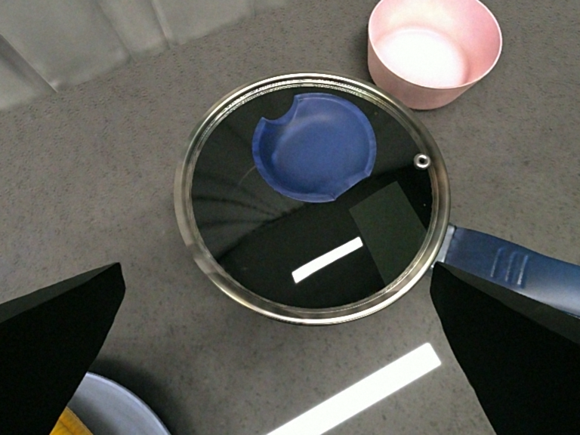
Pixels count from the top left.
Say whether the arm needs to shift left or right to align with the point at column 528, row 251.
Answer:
right
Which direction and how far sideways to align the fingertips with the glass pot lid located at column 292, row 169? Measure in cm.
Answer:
right by 0.4 cm
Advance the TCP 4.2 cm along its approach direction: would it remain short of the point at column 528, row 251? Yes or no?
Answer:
yes
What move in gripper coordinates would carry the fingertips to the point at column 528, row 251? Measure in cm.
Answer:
right by 14.1 cm, down by 3.8 cm, forward by 9.4 cm
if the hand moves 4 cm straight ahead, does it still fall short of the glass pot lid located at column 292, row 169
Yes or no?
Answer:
yes
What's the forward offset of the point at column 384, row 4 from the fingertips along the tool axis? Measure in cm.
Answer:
28.7 cm
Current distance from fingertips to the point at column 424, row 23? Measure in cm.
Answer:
36.3 cm
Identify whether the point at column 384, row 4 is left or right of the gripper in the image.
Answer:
right
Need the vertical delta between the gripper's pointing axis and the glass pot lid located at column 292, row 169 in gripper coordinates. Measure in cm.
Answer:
up by 1.1 cm
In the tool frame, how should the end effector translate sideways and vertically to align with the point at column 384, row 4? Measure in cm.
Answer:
right by 9.2 cm, up by 12.2 cm
